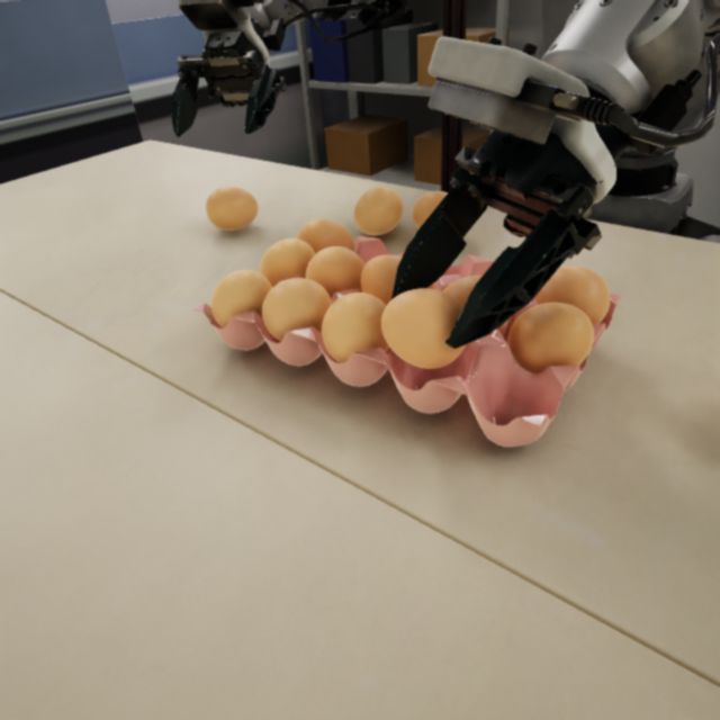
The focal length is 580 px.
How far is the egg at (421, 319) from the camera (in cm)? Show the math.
Physical span ≈ 4.1 cm
Opposite edges: (420, 289), (425, 368)
Span in pixels = √((425 − 420)² + (368 − 289)²) = 79 px
Distance from the camera = focal length × physical span / span in pixels = 580 × 4.1 / 79 = 30.1 cm
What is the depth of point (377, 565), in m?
0.255
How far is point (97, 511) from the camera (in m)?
0.292
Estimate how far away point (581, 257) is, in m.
0.493
